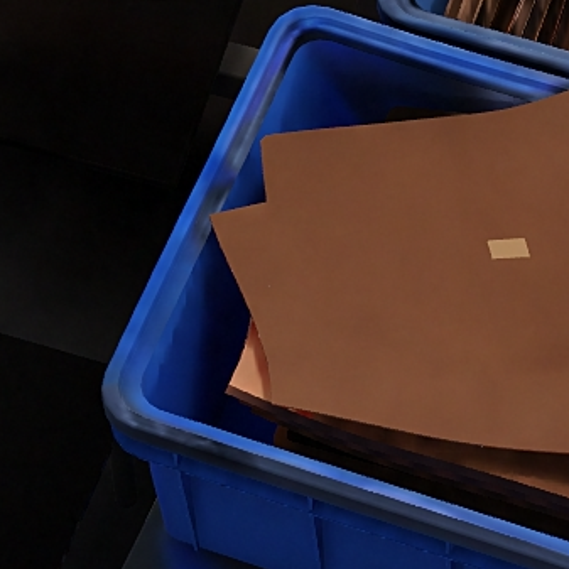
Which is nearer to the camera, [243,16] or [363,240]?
[363,240]

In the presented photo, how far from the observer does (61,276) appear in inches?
124.60

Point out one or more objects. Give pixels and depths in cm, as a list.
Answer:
- brown panel (451, 314): 231.6 cm

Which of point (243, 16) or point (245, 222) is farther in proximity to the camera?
point (243, 16)

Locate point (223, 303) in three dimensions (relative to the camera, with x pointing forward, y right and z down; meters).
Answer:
(2.434, -0.044, 0.013)

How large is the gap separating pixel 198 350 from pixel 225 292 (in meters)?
0.053

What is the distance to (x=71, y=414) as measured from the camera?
2.694 meters

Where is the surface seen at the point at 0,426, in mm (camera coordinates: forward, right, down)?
(2690, -227, 114)

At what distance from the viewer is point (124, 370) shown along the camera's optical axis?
7.489 feet

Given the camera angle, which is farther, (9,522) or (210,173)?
(9,522)

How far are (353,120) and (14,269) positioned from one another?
744mm

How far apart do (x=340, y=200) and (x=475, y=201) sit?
95 millimetres

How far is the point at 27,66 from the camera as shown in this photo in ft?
10.426

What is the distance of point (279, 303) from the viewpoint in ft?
7.587

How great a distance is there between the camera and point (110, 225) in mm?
3195

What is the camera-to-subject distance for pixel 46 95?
3166 millimetres

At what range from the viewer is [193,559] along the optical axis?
2435 mm

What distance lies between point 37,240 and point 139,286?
0.111 meters
